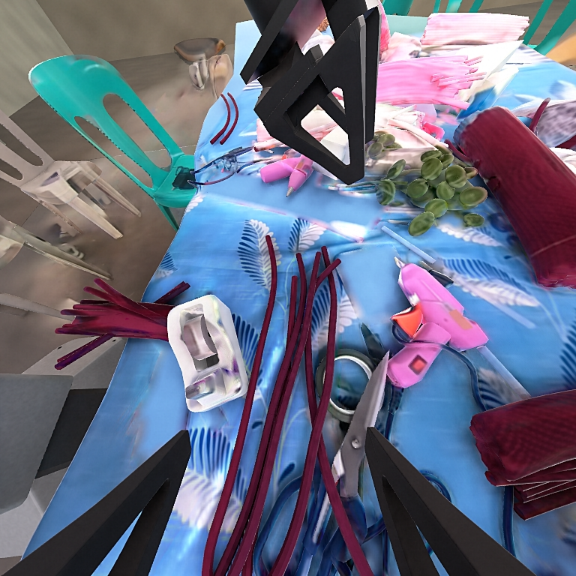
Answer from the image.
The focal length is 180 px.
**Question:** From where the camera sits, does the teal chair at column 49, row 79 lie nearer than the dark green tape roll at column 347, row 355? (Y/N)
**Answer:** N.

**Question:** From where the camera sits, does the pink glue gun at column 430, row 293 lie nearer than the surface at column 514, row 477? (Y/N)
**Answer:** N.

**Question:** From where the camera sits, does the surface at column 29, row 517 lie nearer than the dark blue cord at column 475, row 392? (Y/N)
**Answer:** N.

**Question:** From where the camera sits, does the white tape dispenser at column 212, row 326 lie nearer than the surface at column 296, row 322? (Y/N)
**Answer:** Y.

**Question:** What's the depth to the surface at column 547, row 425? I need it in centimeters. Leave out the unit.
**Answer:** 13.2

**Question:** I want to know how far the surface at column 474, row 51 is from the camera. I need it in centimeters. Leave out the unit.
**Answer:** 37.5

